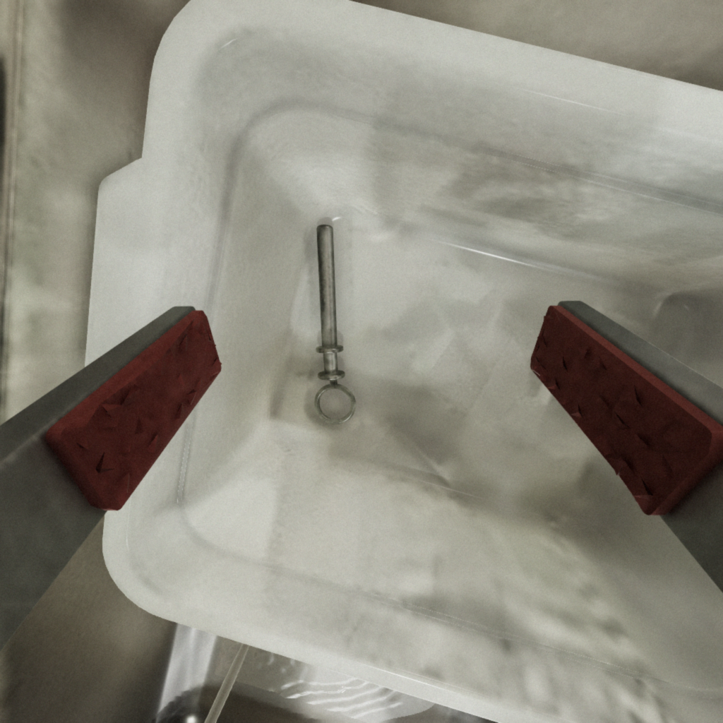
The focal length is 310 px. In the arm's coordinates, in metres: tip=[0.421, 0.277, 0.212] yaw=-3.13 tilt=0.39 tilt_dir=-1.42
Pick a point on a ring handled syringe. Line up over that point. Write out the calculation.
Ring handled syringe: pixel (332, 375)
Going straight down, the gripper lands at: (384, 316)
Error right in the image ≈ -0.033 m
Error up in the image ≈ -0.037 m
Image right, in the arm's axes = (cos(yaw), sin(yaw)) = (cos(-3.13), sin(-3.13)) = (-1.000, -0.012)
Image up, in the arm's axes = (-sin(yaw), cos(yaw)) = (0.012, -1.000)
Move = error right × image right + error up × image up = -0.033 × (-1.000, -0.012) + (-0.037) × (0.012, -1.000) = (0.033, 0.037) m
New position = tip + move = (0.421, 0.277) + (0.033, 0.037) = (0.454, 0.314) m
Length of the move = √(0.033² + 0.037²) = 0.050 m
Lined up to begin with (within 0.02 m)? 0.050 ≥ 0.02, so no
